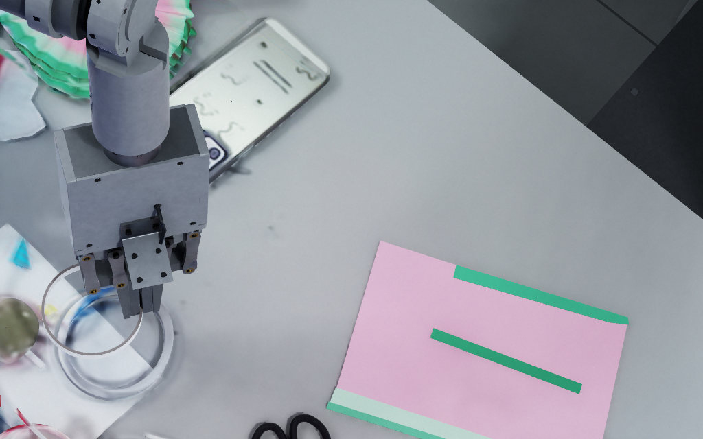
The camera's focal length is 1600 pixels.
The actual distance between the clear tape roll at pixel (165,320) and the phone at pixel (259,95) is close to 21 centimetres.
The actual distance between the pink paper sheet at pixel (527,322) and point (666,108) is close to 54 centimetres.
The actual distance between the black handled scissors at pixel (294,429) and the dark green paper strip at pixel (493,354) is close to 17 centimetres.
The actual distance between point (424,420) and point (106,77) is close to 45 centimetres.
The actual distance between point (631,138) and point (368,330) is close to 57 centimetres.
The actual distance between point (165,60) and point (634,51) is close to 145 centimetres.
